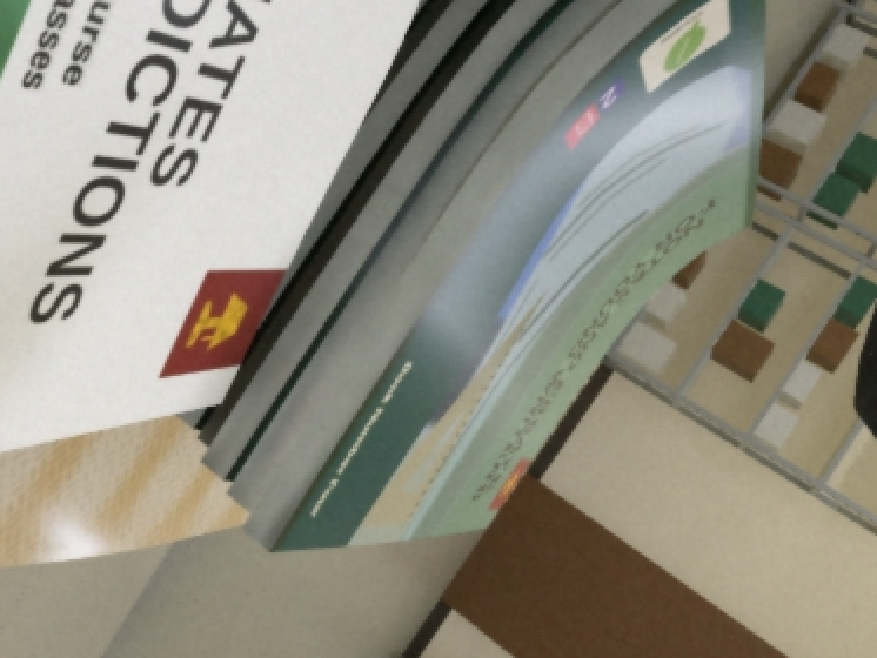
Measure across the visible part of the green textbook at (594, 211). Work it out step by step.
Actual size ~ 21.5 cm
Opposite edges: (299, 549), (766, 15)
Size in pixels = sqrt((766 - 299)**2 + (549 - 15)**2) = 709 px
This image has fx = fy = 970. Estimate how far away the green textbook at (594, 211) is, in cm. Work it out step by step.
Depth = focal length * actual size / size in pixels = 970 * 21.5 / 709 = 29.4 cm
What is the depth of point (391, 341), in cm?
26.8
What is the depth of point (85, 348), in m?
0.209
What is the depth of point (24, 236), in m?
0.177
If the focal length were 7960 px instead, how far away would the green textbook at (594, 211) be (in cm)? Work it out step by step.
Depth = focal length * actual size / size in pixels = 7960 * 21.5 / 709 = 241.4 cm
